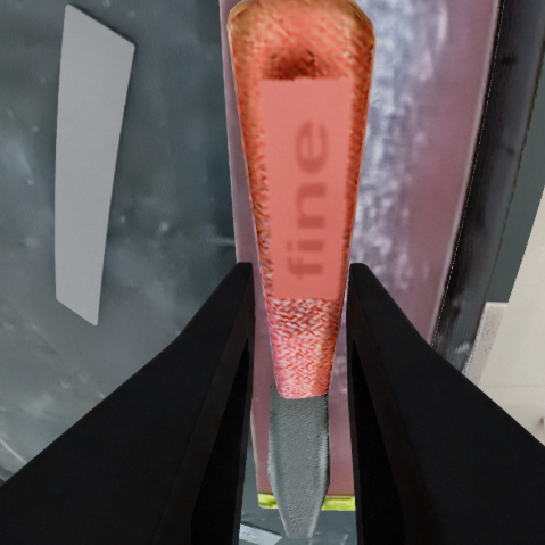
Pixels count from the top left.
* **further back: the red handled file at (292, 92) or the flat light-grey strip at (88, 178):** The flat light-grey strip.
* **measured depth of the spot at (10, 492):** 1.9 inches.
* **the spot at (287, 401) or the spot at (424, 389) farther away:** The spot at (287, 401).
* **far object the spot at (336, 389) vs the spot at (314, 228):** The spot at (336, 389).
